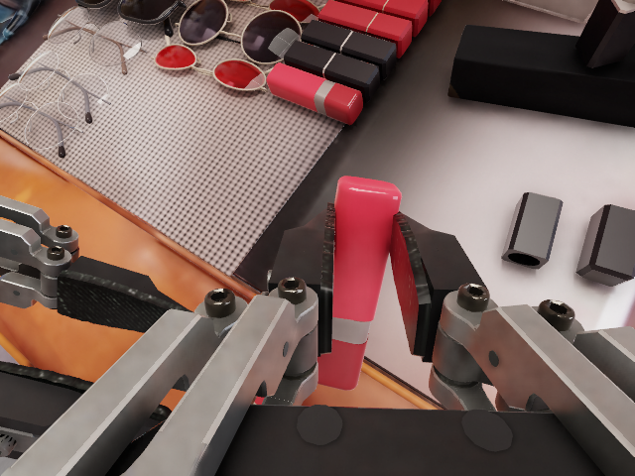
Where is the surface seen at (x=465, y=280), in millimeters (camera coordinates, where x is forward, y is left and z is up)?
(80, -32, -9)

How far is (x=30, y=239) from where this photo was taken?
13.3 centimetres

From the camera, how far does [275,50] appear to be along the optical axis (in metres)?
0.319

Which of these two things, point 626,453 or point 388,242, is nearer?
point 626,453

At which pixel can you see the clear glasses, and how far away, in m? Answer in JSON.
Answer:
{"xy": [44, 64], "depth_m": 0.374}

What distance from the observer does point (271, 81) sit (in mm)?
291

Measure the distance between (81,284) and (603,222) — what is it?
251 mm

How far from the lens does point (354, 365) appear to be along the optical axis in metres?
0.135

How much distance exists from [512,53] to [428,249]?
0.207 m

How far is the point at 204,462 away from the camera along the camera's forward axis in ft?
0.123

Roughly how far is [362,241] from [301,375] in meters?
0.055

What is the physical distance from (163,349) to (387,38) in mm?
295

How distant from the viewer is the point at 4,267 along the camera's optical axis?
0.154m

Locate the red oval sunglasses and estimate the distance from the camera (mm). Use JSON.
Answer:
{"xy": [173, 57], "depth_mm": 340}

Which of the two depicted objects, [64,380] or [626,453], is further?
[64,380]

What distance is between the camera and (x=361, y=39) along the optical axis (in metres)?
0.284

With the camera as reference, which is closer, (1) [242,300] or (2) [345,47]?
(1) [242,300]

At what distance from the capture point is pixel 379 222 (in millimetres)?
118

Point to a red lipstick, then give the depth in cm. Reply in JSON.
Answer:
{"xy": [345, 100], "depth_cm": 26.8}

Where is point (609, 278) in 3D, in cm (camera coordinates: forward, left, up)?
(20.0, -15.5, -2.1)
